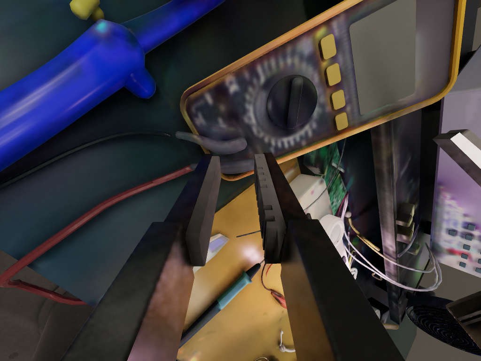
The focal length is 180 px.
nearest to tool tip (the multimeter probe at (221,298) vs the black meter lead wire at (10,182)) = The black meter lead wire
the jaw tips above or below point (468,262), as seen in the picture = Above
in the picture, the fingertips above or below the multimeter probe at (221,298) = Above
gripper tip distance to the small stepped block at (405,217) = 12 in
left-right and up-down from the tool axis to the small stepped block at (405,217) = Right by 9 in, then down by 5 in
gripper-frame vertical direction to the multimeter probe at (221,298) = Down
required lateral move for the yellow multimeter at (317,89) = Right
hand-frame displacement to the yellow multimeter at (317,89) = Right by 2 in, then up by 1 in, then forward by 3 in
